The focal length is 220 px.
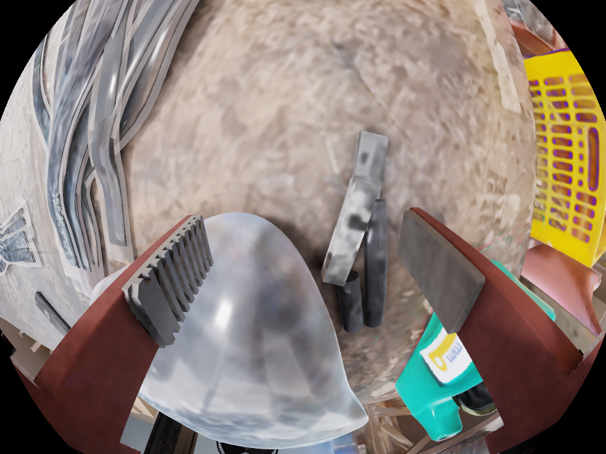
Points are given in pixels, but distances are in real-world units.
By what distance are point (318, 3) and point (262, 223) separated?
0.179 metres

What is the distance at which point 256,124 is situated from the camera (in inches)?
5.55

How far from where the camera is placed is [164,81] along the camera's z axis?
0.125 m

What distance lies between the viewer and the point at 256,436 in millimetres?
106

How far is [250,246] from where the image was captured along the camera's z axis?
0.115 meters

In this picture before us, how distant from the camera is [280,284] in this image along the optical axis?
0.115 meters

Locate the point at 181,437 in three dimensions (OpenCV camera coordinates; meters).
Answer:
(-0.389, 0.673, 0.397)

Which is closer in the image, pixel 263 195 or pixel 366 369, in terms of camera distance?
pixel 263 195

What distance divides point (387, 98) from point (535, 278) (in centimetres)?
40.3

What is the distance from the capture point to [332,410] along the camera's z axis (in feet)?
0.394

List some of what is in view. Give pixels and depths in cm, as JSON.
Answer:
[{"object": "blue-grey strips", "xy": [55, 211], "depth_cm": 11.9}]

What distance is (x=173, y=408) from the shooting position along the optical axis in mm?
99

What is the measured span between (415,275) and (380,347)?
0.622 ft

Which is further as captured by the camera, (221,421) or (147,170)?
(147,170)

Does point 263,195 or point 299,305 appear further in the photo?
point 263,195

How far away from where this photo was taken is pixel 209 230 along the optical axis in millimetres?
123

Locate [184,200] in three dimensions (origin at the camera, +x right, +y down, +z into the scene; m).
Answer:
(-0.092, -0.021, 0.155)

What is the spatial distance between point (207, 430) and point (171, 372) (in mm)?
62
